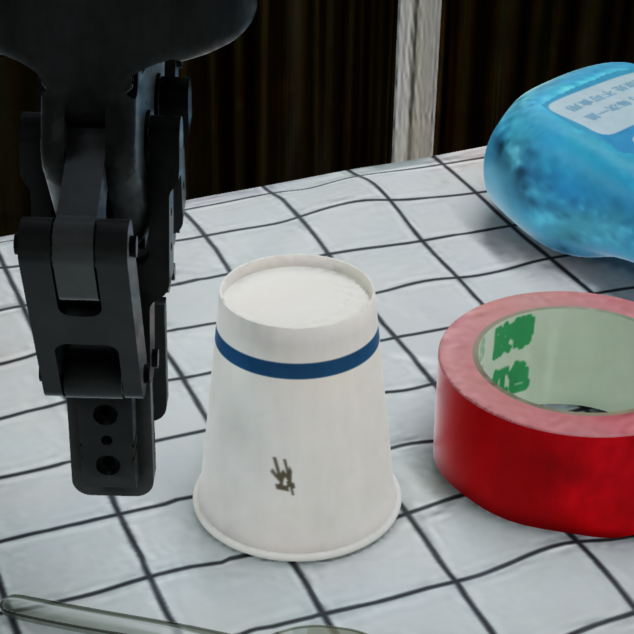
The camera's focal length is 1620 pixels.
1. The surface at (312, 153) is how far from the camera? Use inches.
51.2 inches.
2. The white paper cup at pixel (301, 454) is how far from the camera? Use inches.
20.8 inches.
3. The surface at (426, 23) is how far from the camera? Use inches.
56.5 inches.
4. The surface at (296, 421) is how far from the camera? Use inches.
20.6 inches.
5. The surface at (107, 239) is how far from the camera? Use inches.
14.0 inches.
